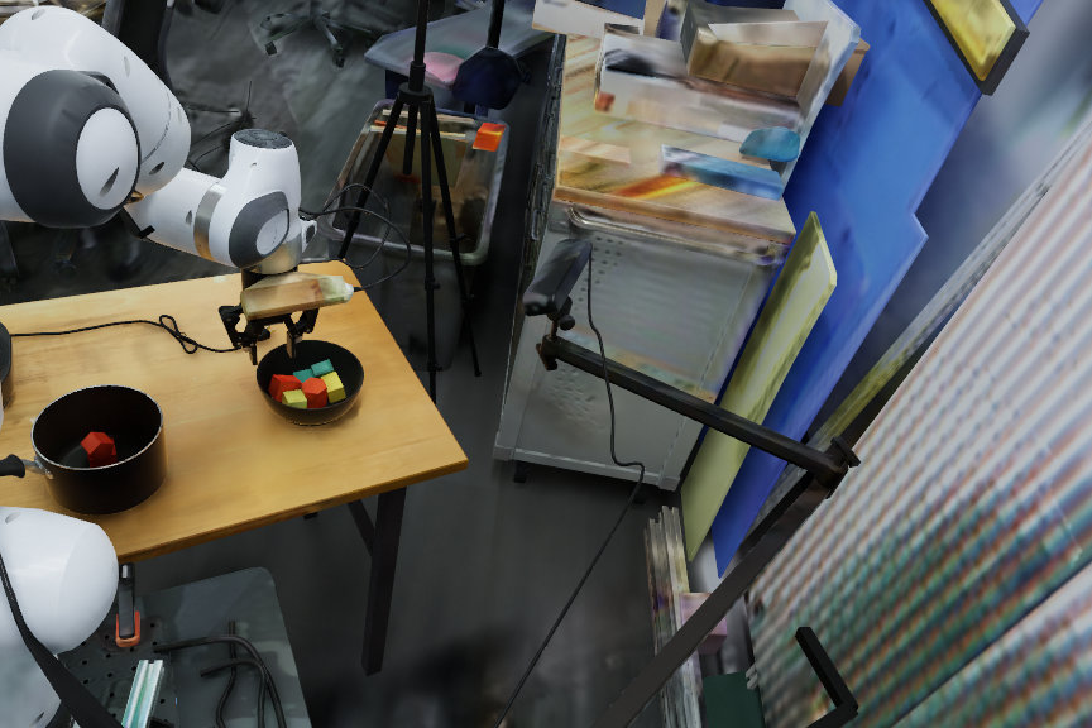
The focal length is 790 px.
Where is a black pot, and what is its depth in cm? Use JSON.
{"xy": [96, 405], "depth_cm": 116.1}
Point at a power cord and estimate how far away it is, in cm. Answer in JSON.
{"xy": [176, 334], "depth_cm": 138.7}
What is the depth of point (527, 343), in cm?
187.4
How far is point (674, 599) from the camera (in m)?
1.943
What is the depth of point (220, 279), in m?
1.542
